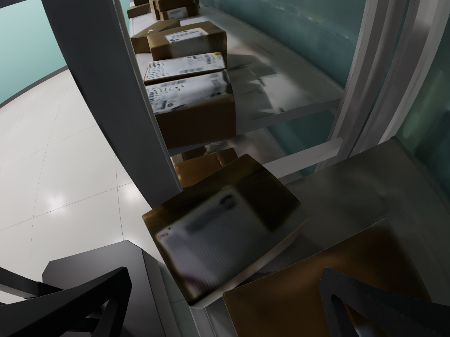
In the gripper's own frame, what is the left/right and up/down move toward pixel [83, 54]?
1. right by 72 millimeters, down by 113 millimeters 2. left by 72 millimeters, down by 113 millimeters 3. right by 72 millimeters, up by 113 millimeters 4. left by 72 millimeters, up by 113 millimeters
4

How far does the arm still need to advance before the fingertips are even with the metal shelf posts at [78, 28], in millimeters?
9 millimeters

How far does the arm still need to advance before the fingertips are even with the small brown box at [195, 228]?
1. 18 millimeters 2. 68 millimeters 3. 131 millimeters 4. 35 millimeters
2

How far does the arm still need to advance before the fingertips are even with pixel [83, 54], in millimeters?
17 millimeters

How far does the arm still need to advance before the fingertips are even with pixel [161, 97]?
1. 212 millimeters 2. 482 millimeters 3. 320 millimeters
1

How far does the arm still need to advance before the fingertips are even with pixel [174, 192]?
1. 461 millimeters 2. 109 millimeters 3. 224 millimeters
2

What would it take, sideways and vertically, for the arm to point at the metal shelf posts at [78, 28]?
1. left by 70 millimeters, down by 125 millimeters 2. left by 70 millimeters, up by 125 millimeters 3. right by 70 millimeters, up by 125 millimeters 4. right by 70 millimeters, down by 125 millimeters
2

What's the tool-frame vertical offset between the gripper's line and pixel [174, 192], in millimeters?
up by 7 millimeters

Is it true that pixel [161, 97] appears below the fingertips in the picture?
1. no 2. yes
1

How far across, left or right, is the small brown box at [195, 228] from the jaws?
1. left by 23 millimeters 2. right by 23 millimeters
1

